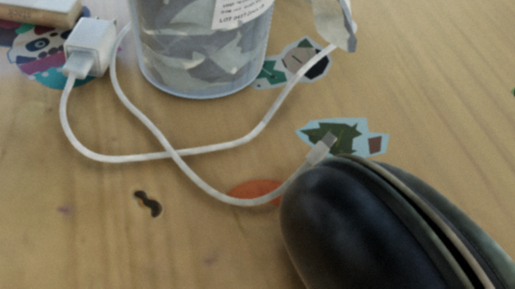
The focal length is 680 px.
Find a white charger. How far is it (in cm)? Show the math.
Position in the image: (88, 34)
Edge pixels: (63, 44), (111, 51)
Span in the image = sqrt((111 - 63)^2 + (51 - 44)^2) = 49 px
True span: about 3.2 cm
Distance = focal length * true span / span in the image = 680 * 3.2 / 49 = 44.4 cm
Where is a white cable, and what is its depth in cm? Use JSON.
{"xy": [321, 151], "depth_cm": 34.4}
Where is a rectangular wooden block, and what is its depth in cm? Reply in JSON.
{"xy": [26, 6], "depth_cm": 48.4}
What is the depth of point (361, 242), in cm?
25.1
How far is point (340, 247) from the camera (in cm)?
25.8
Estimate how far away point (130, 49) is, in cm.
46.6
